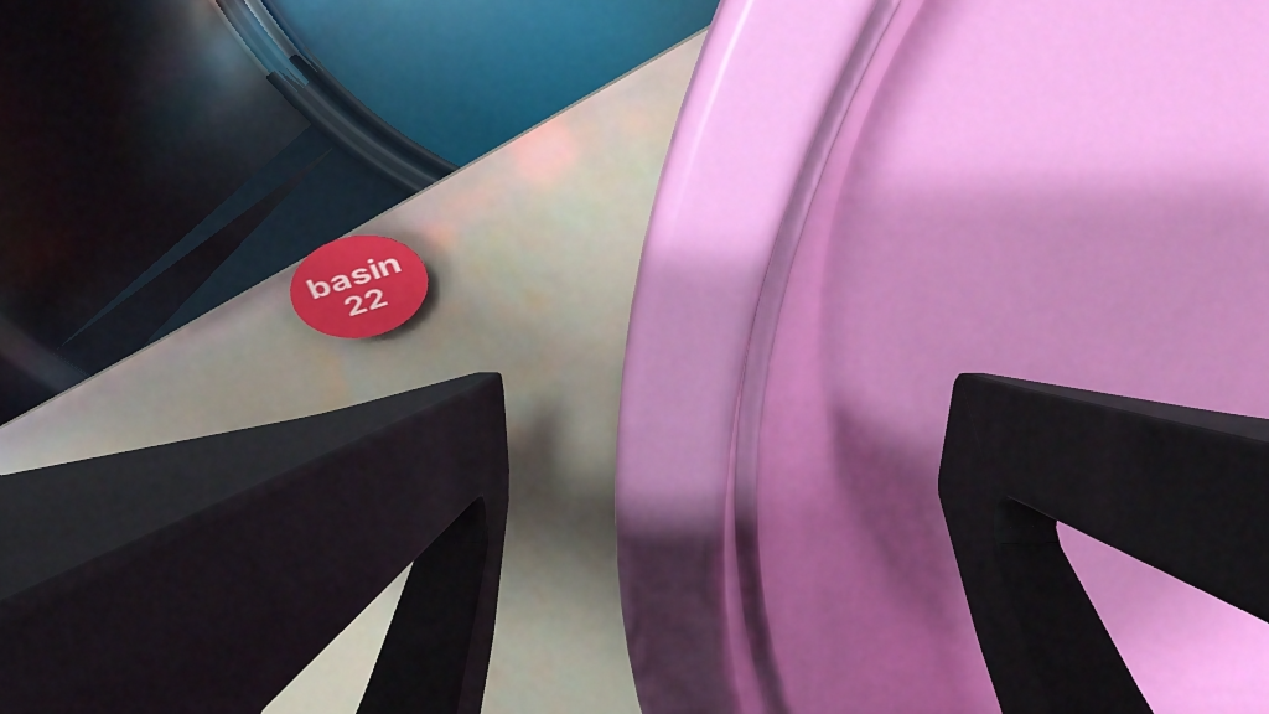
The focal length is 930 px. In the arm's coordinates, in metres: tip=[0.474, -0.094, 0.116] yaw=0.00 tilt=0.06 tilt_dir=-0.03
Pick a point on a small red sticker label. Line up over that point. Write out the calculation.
Small red sticker label: pixel (352, 274)
Going straight down, the gripper lands at: (662, 219)
Error right in the picture ≈ -0.054 m
Error up in the picture ≈ -0.008 m
Picture right, in the arm's axes = (cos(yaw), sin(yaw)) = (cos(0.00), sin(0.00)) = (1.000, 0.000)
Picture up, in the arm's axes = (-sin(yaw), cos(yaw)) = (0.000, 1.000)
Move = error right × picture right + error up × picture up = -0.054 × (1.000, 0.000) + (-0.008) × (0.000, 1.000) = (-0.054, -0.008) m
Target = tip + move = (0.474, -0.094) + (-0.054, -0.008) = (0.420, -0.102) m
Distance to move = √((-0.054)² + (-0.008)²) = 0.055 m
Lined up before moving (within 0.02 m)? 0.055 ≥ 0.02, so no
